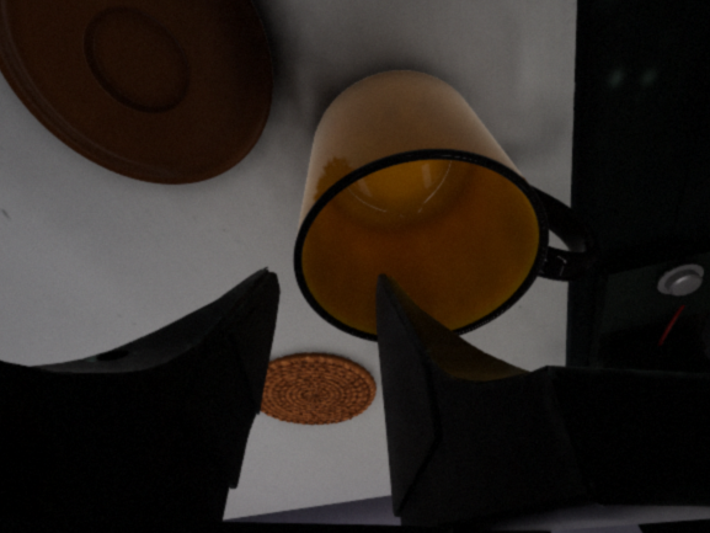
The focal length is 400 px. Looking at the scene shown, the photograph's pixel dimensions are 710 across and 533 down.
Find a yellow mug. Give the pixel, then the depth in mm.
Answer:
[412,219], 225 mm

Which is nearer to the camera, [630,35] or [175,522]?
[175,522]

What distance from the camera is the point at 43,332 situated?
0.294 metres

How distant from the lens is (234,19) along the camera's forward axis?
0.161 meters

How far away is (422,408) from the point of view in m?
0.076

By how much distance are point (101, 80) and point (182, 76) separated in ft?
0.115

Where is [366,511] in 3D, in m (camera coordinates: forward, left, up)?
(0.558, -0.015, -0.336)

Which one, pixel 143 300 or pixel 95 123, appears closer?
pixel 95 123

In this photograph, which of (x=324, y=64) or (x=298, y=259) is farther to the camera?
(x=324, y=64)

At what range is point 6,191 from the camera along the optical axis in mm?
216

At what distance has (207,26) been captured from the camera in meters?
0.162

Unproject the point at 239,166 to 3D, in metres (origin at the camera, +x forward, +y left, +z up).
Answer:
(0.211, 0.061, 0.052)

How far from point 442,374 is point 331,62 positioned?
0.516 feet

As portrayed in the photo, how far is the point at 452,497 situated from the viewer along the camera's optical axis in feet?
0.204

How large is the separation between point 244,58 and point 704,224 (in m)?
0.271

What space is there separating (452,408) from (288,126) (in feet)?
0.555

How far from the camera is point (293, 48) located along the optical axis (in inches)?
6.85

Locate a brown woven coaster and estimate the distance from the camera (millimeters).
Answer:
[292,394], 348 millimeters

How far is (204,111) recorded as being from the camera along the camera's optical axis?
7.29 inches
